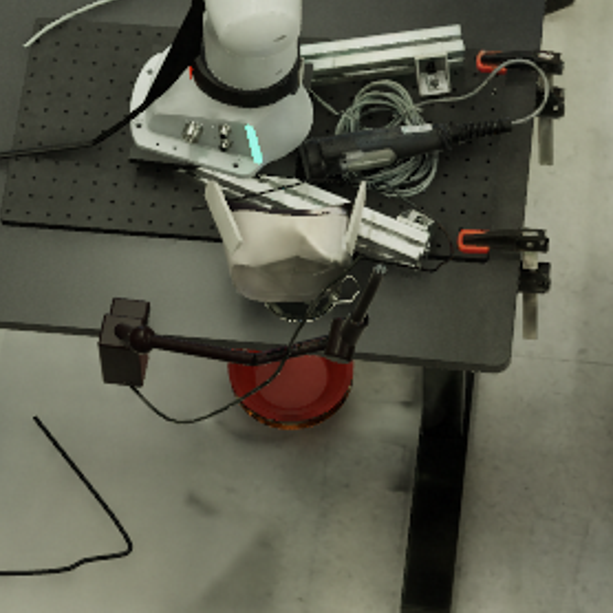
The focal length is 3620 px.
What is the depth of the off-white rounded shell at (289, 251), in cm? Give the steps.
Real size ≈ 15.0 cm
Edges: (225, 251), (352, 251)
Size in pixels = 352 - 225 = 127 px
Depth = focal length * real size / size in pixels = 3620 * 15.0 / 127 = 427.6 cm
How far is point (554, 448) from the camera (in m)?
5.034
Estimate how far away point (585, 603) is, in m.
4.897
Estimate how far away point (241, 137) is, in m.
4.380
